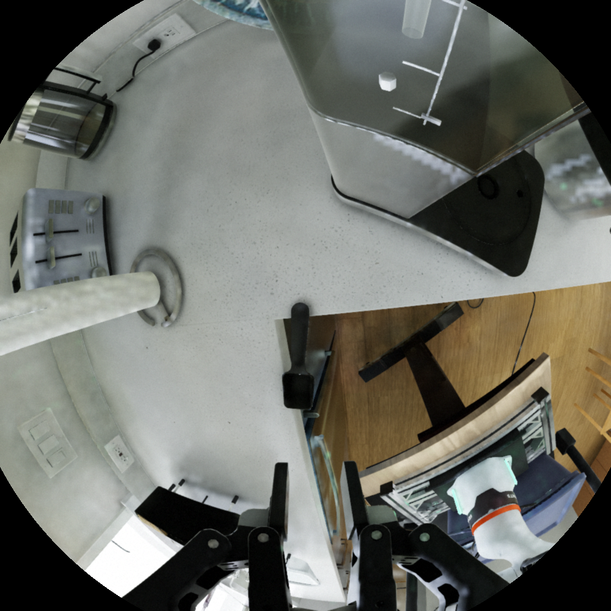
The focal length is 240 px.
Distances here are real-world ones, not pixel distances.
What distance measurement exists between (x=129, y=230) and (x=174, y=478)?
70.5 centimetres

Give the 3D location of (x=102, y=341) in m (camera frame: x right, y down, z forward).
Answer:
(-0.507, 0.089, 0.441)

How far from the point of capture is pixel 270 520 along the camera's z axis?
6.6 centimetres

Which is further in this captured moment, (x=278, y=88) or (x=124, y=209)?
(x=124, y=209)

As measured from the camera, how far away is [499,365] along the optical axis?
109.0 centimetres

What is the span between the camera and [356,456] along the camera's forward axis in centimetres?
143.5

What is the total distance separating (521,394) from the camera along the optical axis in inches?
14.66

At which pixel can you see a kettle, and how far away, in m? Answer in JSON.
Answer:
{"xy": [88, 144], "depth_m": 0.287}

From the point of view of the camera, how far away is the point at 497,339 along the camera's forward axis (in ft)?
3.499

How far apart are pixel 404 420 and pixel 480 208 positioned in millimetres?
1443

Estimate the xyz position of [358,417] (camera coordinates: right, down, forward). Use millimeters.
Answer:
(335, 706, 1356)

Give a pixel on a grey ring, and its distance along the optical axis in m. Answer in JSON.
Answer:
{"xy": [176, 309], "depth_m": 0.345}

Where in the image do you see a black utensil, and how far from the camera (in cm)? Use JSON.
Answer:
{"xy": [294, 389], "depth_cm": 33.4}

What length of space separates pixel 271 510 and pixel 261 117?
40.2 cm

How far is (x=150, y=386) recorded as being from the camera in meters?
0.424

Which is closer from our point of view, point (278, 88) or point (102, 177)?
point (278, 88)

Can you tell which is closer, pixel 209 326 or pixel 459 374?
pixel 209 326

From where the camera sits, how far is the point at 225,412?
0.385m

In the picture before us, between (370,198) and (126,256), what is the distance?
1.439ft

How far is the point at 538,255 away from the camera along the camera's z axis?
220mm
